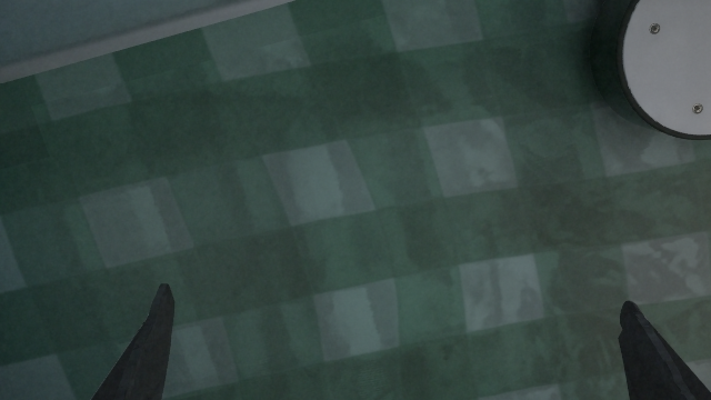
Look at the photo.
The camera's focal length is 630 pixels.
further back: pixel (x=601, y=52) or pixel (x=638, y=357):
Pixel (x=601, y=52)
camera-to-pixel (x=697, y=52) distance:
8.1 inches
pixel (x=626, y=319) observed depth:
4.1 inches
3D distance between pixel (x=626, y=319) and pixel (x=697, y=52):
5.5 inches
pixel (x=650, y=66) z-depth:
8.2 inches
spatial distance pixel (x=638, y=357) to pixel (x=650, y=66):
5.5 inches
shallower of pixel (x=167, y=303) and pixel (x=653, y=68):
Pixel (x=167, y=303)
